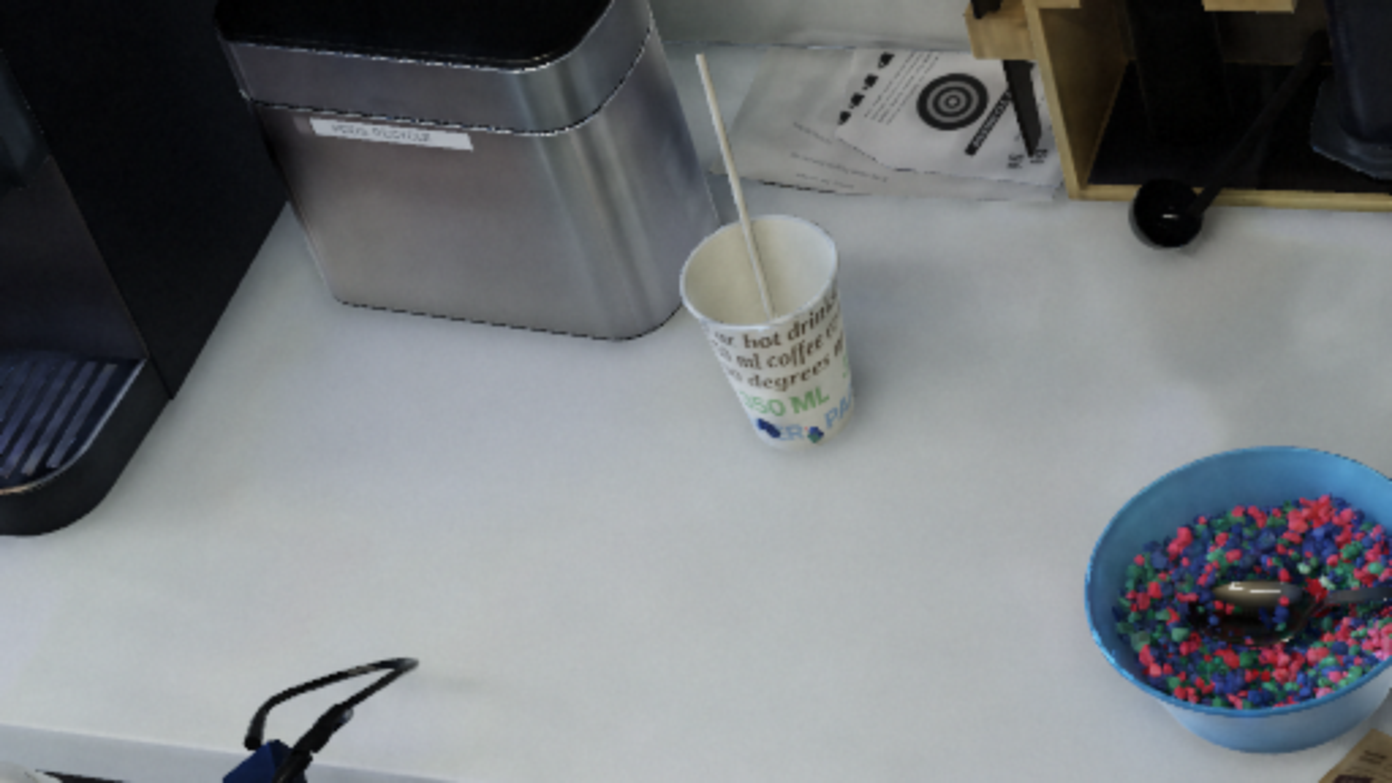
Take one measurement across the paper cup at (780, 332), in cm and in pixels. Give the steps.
Physical size ~ 7.4 cm
Opposite edges: (710, 339), (842, 327)
Apparent size = sqrt((842 - 710)**2 + (339 - 327)**2) = 133 px
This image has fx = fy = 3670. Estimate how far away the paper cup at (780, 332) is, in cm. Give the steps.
Distance from the camera = focal length * physical size / apparent size = 3670 * 7.4 / 133 = 204.2 cm
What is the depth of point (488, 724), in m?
1.960
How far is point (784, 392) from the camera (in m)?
2.006
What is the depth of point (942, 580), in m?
1.953
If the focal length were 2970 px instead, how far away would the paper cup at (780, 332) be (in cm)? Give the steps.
Distance from the camera = focal length * physical size / apparent size = 2970 * 7.4 / 133 = 165.2 cm
